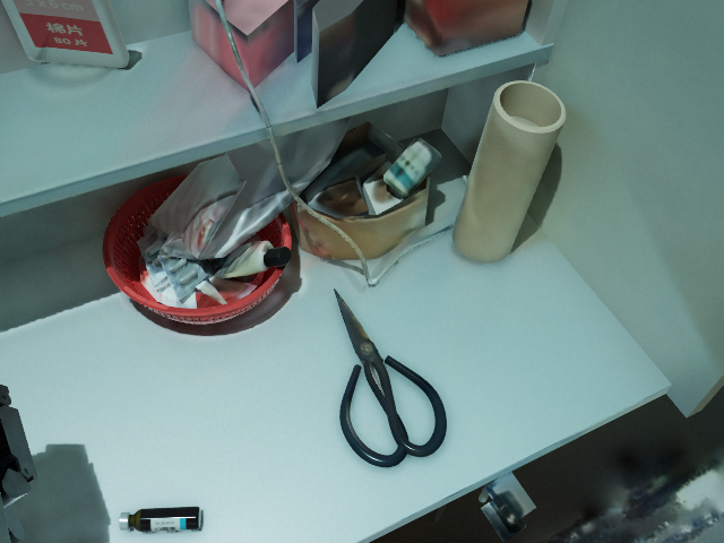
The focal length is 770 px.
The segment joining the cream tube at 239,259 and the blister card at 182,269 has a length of 2.1 inches.
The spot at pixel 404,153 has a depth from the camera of 30.3 inches.
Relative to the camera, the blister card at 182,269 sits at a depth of 28.6 inches.
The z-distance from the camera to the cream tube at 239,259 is 28.9 inches.
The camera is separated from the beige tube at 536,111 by 28.3 inches.
